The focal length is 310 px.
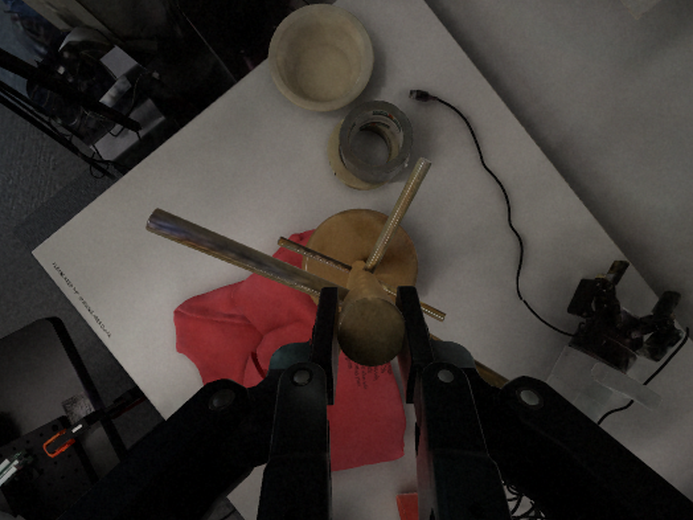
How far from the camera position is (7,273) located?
1.310 metres

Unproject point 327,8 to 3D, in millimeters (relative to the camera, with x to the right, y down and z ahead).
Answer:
(-27, -375, 461)

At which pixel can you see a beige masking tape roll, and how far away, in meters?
(341, 173), 0.478 meters

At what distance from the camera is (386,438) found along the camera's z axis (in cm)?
47.0

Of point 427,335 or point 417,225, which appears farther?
point 417,225

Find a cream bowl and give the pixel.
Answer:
(324, 77)

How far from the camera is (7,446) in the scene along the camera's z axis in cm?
51.0

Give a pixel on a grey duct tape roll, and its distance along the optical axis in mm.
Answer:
(390, 113), 424 mm

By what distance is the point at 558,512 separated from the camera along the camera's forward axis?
7.0 centimetres

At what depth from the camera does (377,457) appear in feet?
1.526

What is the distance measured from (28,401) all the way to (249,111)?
60.0 cm

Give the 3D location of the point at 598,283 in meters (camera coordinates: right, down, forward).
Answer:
(0.366, 0.035, 0.432)

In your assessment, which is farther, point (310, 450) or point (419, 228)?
point (419, 228)

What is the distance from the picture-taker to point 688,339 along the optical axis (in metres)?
0.477

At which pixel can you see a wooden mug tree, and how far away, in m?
[355,253], 0.431 m

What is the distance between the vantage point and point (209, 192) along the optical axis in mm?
513

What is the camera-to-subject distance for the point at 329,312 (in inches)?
4.05

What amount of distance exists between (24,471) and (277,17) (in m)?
1.060

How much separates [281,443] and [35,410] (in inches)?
27.87

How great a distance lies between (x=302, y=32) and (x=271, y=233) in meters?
0.318

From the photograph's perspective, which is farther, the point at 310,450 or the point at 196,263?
the point at 196,263
